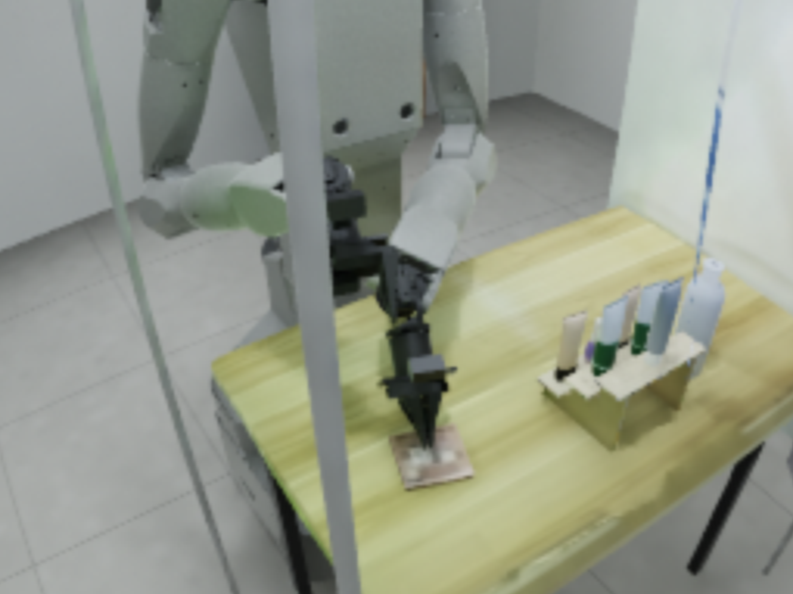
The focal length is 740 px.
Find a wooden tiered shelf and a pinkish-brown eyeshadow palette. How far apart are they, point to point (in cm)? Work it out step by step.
Wooden tiered shelf: pixel (598, 415), depth ≈ 103.4 cm
Pinkish-brown eyeshadow palette: pixel (452, 455), depth ≈ 102.6 cm
Offset in the image plane ≈ 21.7 cm
Depth offset = 103.4 - 102.6 = 0.8 cm
Total distance = √(offset in the image plane² + depth offset²) = √(21.7² + 0.8²) = 21.7 cm
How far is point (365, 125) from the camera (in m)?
1.071
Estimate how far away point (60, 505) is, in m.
1.879
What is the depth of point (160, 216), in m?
1.122
